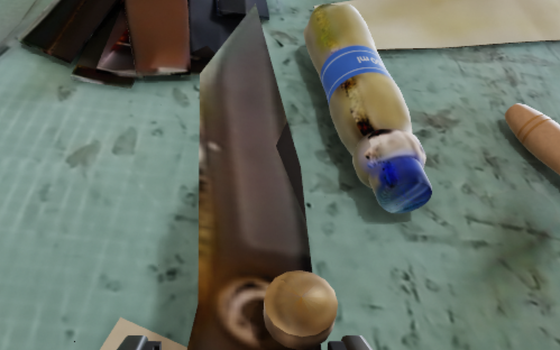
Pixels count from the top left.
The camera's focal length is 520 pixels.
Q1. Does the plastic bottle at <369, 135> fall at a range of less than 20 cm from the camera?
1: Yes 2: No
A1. 2

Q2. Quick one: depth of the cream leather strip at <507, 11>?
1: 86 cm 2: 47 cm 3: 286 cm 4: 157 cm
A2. 2

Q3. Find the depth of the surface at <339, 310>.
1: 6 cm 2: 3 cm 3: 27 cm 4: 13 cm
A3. 3

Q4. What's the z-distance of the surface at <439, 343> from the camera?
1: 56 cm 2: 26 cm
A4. 2

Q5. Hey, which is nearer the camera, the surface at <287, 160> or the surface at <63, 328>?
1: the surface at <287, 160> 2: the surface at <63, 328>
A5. 1

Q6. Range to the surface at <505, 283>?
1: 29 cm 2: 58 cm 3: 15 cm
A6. 1

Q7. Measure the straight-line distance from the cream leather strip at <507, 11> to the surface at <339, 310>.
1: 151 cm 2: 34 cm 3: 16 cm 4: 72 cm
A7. 2

